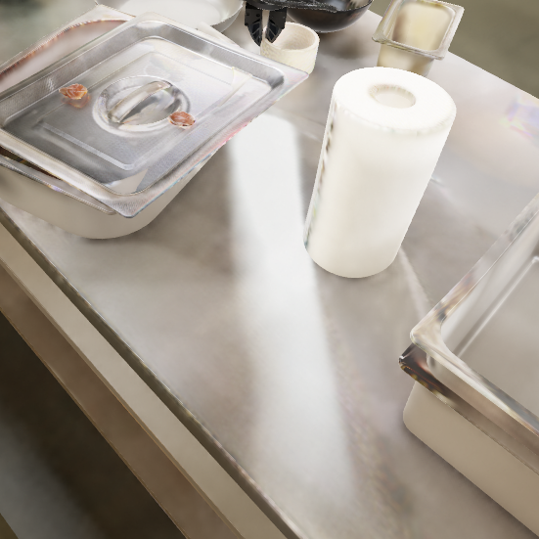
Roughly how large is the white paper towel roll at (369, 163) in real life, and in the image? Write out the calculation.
Actual span ≈ 22.8 cm
Opposite edges: (327, 270), (406, 71)
Span in pixels = √((406 - 327)² + (270 - 71)²) = 214 px
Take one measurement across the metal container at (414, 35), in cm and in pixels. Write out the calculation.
Actual span ≈ 10.8 cm
Opposite edges: (377, 26), (449, 44)
Span in pixels = √((449 - 377)² + (44 - 26)²) = 74 px
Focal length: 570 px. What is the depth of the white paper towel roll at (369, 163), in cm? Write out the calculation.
Depth = focal length · actual span / span in pixels = 570 · 22.8 / 214 = 60.7 cm
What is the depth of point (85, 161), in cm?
59.9
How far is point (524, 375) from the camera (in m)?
0.557
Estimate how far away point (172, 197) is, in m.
0.695
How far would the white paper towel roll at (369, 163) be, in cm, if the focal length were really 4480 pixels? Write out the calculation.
Depth = focal length · actual span / span in pixels = 4480 · 22.8 / 214 = 477.3 cm
